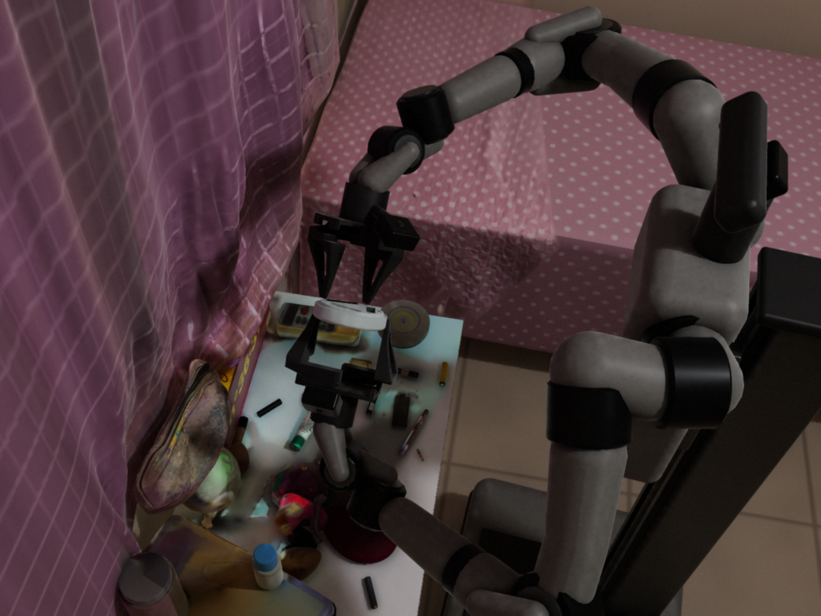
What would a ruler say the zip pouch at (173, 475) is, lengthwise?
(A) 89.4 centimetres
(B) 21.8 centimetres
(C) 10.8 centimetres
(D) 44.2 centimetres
B
